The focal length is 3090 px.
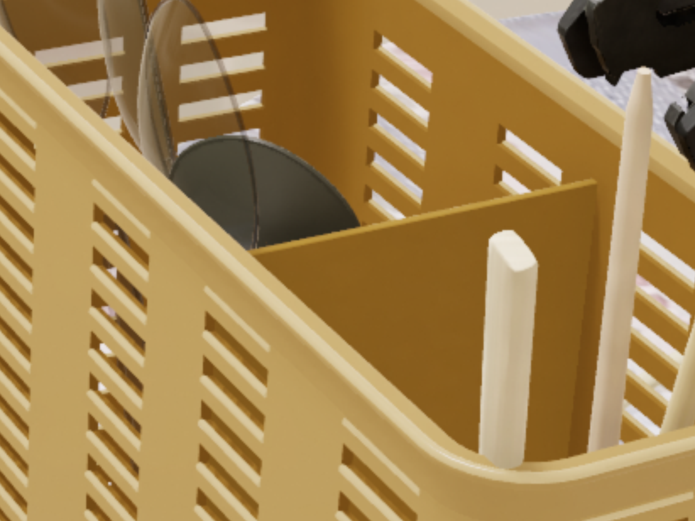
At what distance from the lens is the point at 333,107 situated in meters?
0.636

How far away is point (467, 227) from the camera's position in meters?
0.547

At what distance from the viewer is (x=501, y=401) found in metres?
0.434

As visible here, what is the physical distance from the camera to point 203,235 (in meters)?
0.502

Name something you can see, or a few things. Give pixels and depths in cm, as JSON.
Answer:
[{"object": "chopstick", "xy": [508, 354], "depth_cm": 42.6}]

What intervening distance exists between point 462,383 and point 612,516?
0.357 feet

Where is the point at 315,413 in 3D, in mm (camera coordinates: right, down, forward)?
(-5, 24, 485)

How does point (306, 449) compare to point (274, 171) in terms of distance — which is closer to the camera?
point (306, 449)

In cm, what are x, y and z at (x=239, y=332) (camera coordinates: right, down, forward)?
(-1.8, 1.2, 50.4)

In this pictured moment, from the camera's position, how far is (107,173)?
536 mm

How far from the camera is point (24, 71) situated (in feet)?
1.817

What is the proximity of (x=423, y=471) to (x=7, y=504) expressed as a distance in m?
0.173

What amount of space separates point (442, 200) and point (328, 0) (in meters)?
0.050

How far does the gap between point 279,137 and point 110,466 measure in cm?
10.5

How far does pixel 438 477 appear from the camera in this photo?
45.3 centimetres

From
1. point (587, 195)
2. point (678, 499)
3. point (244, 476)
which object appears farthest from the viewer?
point (587, 195)

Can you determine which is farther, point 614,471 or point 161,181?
point 161,181

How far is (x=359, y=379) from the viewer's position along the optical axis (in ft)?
1.524
